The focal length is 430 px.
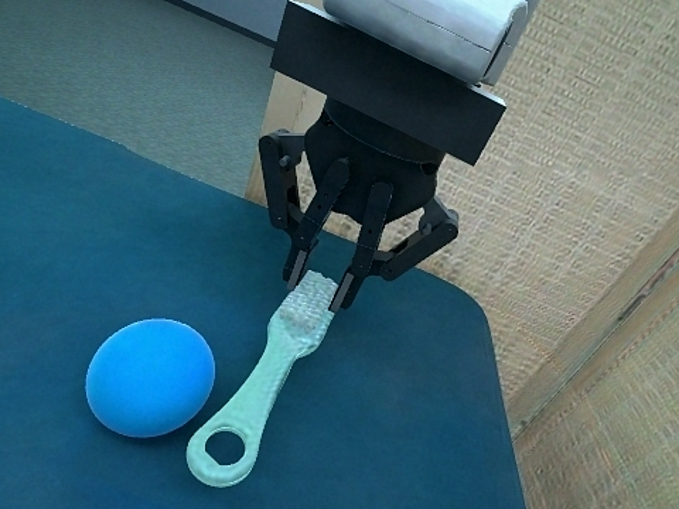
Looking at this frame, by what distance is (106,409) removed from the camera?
8.58 inches

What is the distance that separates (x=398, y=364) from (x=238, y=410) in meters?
0.17

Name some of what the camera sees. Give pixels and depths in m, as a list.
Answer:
- blue ball [160, 362]: 0.221 m
- light green brush [255, 402]: 0.226 m

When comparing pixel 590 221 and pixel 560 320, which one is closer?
pixel 590 221

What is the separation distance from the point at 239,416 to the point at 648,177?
17.99 inches

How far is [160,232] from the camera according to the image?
40.4cm

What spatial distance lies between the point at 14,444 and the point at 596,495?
22.11 inches

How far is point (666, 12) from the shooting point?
1.163 feet

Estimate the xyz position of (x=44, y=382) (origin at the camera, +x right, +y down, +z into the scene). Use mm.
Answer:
(-165, 72, 259)

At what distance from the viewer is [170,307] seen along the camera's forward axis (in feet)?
1.10

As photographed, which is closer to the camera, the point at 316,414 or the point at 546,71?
the point at 316,414

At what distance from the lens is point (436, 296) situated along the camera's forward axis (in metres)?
0.47

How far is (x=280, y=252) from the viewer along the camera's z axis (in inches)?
17.34

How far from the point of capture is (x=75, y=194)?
16.12 inches

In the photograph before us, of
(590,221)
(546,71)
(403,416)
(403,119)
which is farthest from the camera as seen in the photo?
(590,221)

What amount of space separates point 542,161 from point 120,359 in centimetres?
41.6

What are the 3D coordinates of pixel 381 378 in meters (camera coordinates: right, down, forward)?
(0.035, 0.100, 0.342)

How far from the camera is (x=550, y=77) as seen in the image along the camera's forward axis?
0.40 metres
